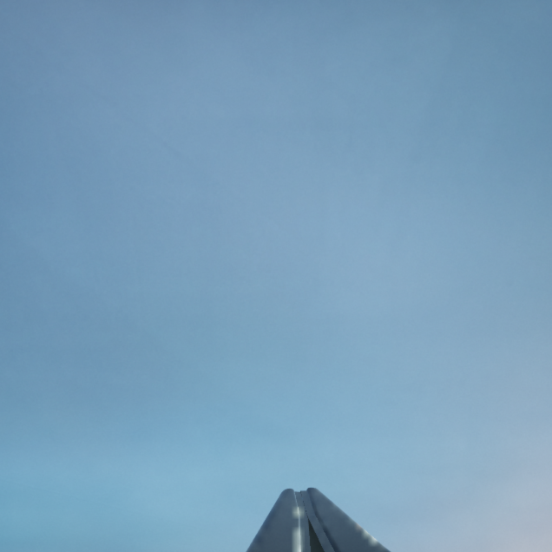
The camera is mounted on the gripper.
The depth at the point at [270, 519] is 72mm.
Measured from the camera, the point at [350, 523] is 69mm away.
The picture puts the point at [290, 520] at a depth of 72mm.
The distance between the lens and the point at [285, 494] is 88mm.
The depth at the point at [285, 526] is 69mm.
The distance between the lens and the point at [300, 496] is 89mm.
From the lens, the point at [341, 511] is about 76mm away.
